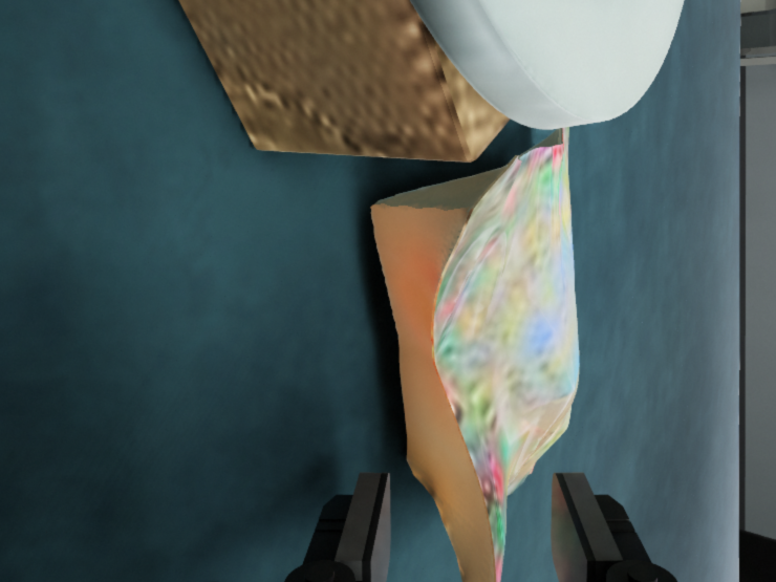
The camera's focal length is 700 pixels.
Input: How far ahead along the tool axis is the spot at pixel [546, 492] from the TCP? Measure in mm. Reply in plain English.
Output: The forward offset of the spot at pixel [546, 492] from the gripper's fingertips along the approach axis is 118mm.
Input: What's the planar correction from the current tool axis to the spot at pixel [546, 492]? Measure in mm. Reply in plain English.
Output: To line the gripper up with the spot at pixel [546, 492] in its own frame, it should move 35mm to the right and 56mm down.
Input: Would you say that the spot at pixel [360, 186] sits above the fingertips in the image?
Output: Yes.
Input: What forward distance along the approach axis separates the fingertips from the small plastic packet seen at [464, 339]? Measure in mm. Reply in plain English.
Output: Projected onto the approach axis, the distance from the fingertips to the small plastic packet seen at [464, 339] comes to 20mm.
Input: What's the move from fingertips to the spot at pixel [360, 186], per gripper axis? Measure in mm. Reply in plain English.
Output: The TCP reaches the spot at pixel [360, 186] after a tool-frame translation of 28mm to the left, 75mm up and 30mm forward.
